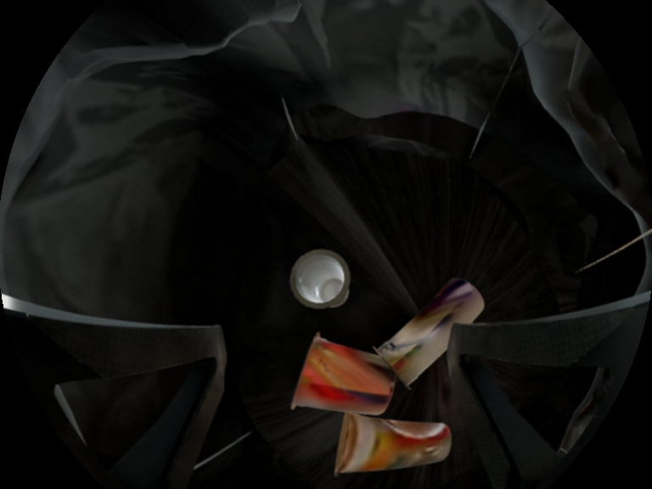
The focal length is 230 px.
Do you think point (375, 97) or the orange cup at (328, 379) is closer to the camera?

the orange cup at (328, 379)

Which has the larger distance to the camera, point (120, 94) or point (321, 446)?

point (321, 446)

Let me know the depth of point (413, 454). Report lengths in centimetres.

9.8 centimeters

Next: point (503, 171) or point (148, 400), which is closer to the camera?

point (148, 400)

Tell me how far it is between point (503, 171) and the orange cup at (328, 379). Report lengths in centimetres.

26.8 centimeters

Depth of point (396, 75) from the viewer (centimetres)?

14.8 centimeters

